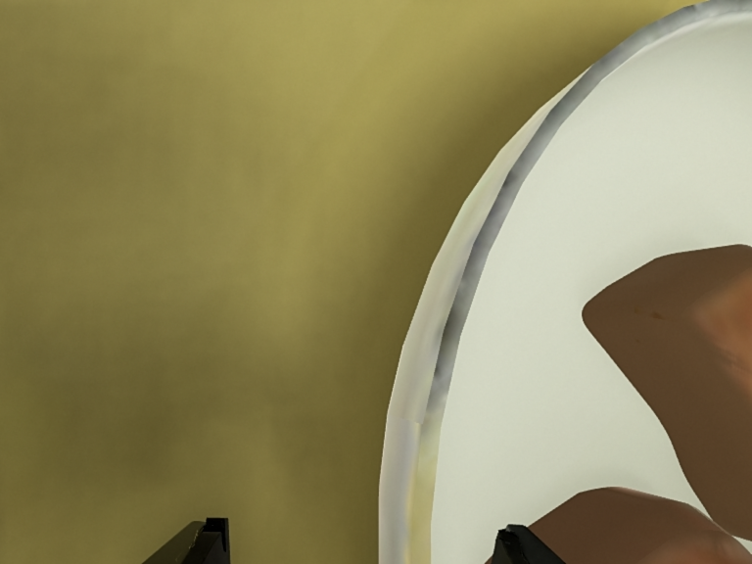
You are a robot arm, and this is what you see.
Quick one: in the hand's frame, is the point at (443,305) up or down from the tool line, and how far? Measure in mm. The gripper's vertical error to the point at (443,305), expressed in its own frame, is 32 millimetres up.
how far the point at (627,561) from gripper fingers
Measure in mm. The gap from the gripper tips to the point at (627,561) is around 55 millimetres.
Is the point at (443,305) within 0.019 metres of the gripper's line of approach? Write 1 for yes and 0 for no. 0
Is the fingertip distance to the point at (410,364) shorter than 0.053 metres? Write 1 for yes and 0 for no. 1
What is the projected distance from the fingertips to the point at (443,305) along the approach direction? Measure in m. Along where the gripper points, the separation between its tips and the point at (443,305) is 0.017 metres.
